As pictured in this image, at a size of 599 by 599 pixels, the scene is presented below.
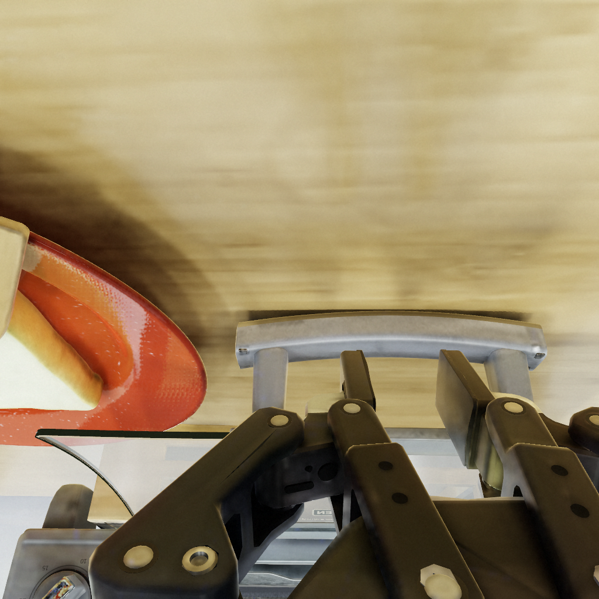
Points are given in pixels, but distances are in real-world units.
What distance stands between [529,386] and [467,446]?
0.082 metres

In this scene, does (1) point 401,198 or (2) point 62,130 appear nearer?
(2) point 62,130

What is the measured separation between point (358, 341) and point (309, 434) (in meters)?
0.095

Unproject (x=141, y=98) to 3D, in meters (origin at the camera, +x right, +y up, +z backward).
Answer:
(-0.042, 0.054, -0.135)

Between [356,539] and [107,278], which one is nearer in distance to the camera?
[356,539]

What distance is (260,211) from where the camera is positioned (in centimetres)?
17.2

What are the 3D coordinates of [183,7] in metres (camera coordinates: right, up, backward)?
(-0.026, 0.066, -0.115)

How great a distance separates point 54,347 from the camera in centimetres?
23.5

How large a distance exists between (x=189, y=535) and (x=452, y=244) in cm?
13.7

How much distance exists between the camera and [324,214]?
17.3cm

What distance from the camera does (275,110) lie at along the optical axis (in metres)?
0.137

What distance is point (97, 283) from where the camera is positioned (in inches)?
6.68

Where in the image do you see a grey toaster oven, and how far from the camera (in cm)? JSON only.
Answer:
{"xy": [513, 361], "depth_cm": 21.1}

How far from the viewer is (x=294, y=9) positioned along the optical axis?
114mm

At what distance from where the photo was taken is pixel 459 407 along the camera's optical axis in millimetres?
146

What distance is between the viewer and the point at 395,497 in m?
0.090

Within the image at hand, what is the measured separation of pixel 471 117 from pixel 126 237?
123 millimetres

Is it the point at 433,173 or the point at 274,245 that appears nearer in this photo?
the point at 433,173
